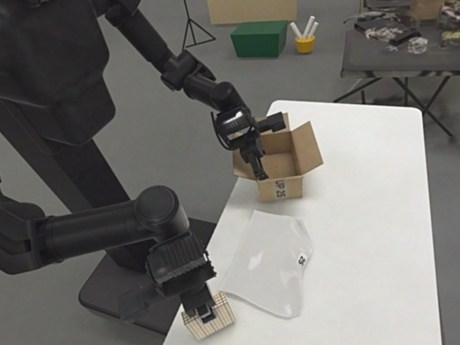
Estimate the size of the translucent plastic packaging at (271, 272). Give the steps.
True size: about 27.1 cm
Opposite edges: (257, 306), (295, 217)
Size in the image = sqrt((295 - 257)^2 + (306 - 217)^2) = 97 px
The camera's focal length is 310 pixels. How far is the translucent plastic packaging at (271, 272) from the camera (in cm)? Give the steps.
Depth = focal length * true size / size in the image = 310 * 27.1 / 97 = 86.6 cm
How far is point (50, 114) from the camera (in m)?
0.748
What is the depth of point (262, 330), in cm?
72.4
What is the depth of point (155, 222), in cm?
50.4
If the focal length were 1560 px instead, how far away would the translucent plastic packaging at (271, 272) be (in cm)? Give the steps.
Depth = focal length * true size / size in the image = 1560 * 27.1 / 97 = 435.8 cm
